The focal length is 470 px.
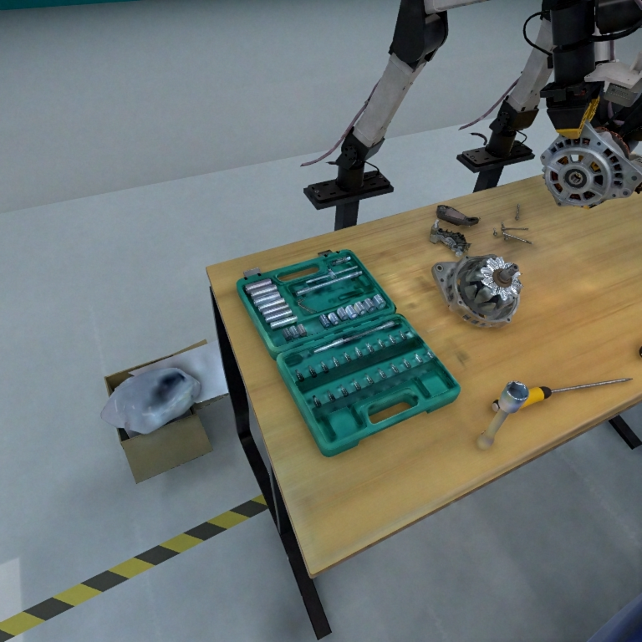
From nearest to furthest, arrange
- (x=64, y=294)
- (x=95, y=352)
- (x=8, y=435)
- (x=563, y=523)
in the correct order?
(x=563, y=523) < (x=8, y=435) < (x=95, y=352) < (x=64, y=294)

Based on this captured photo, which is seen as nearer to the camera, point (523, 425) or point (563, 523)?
point (523, 425)

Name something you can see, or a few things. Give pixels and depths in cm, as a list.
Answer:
- silver extension bar (517, 393): 61.9 cm
- black voltage regulator (455, 216): 108.3 cm
- green tool case (324, 382): 77.3 cm
- rectifier plate (456, 246): 101.9 cm
- silver finned rotor (488, 280): 82.2 cm
- grey alternator component (484, 303): 84.6 cm

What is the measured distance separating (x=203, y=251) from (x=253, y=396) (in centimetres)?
149.2

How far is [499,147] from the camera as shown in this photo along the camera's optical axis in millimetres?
1250

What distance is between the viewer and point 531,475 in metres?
1.48

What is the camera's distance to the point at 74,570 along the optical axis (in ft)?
4.07

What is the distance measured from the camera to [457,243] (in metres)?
1.02

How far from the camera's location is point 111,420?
1321 millimetres

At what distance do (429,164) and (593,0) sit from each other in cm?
213.1

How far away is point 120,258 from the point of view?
206.1 centimetres

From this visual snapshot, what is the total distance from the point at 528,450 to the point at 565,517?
0.88m

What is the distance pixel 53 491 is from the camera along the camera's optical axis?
137.3cm

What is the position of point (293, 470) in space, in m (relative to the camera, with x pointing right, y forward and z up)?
(-0.039, 0.679, -0.216)

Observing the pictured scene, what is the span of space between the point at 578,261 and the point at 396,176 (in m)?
1.74

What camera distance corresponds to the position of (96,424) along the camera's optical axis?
1.52 metres

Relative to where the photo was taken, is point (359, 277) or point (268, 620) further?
point (268, 620)

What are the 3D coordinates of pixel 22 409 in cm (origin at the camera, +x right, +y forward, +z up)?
(-98.3, 154.8, -29.1)
